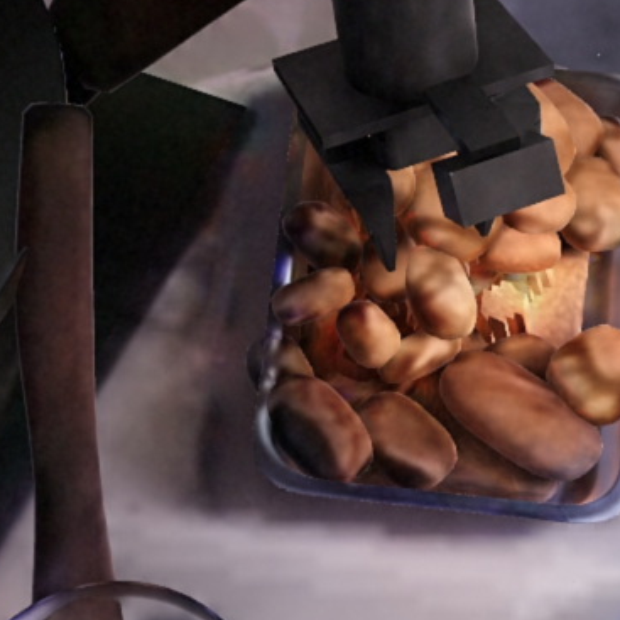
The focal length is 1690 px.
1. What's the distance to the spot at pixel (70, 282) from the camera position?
68.7 cm
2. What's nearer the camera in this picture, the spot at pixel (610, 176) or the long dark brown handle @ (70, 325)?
the long dark brown handle @ (70, 325)
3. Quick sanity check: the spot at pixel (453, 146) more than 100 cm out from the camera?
no
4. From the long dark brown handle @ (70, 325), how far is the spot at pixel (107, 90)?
11.7 cm
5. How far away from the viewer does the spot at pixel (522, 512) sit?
75.2 cm
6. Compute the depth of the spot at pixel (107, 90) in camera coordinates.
74.6 cm
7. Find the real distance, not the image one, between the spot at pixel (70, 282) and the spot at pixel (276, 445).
14.5 cm
